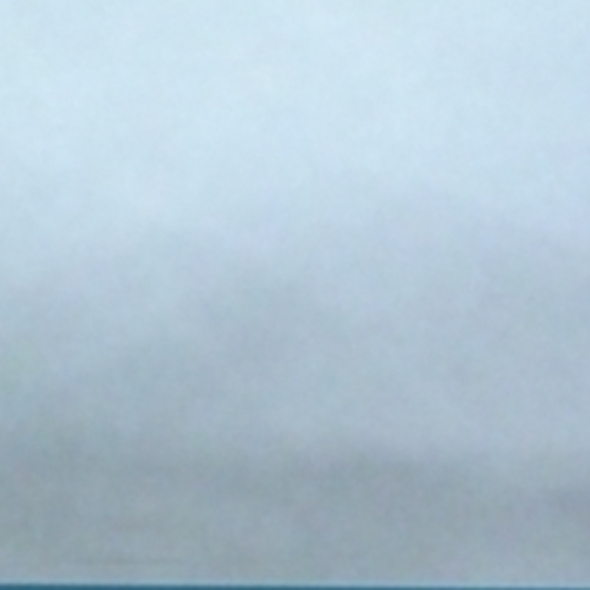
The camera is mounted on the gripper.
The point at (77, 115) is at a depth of 8.7 cm.
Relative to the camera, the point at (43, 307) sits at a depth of 9.7 cm.
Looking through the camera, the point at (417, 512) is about 11.3 cm away.
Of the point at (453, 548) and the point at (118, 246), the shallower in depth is the point at (118, 246).
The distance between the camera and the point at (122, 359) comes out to 10.1 cm.
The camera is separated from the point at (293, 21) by 8.4 cm.
